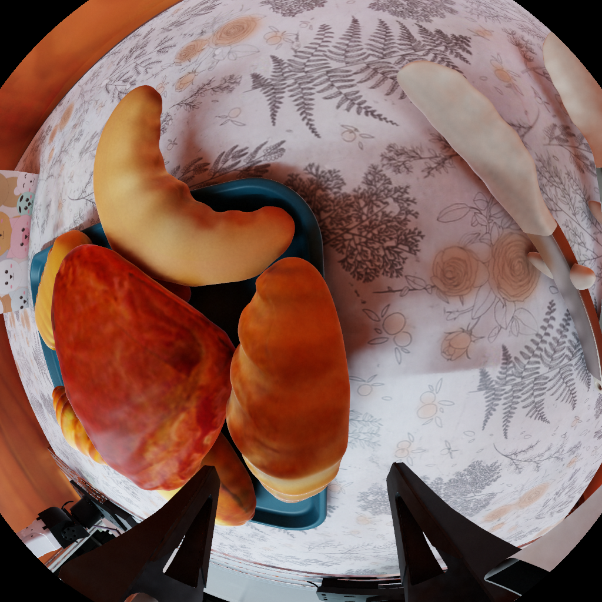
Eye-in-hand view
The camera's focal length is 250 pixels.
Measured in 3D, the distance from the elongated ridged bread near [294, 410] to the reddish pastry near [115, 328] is 0.08 m.
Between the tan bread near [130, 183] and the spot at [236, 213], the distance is 0.05 m.
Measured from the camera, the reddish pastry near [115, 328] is 0.09 m away.
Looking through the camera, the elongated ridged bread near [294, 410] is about 0.08 m away.
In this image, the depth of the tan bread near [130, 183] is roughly 0.09 m.
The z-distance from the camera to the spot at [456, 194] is 0.11 m.
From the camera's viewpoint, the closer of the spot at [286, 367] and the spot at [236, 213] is the spot at [286, 367].
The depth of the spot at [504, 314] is 0.11 m.
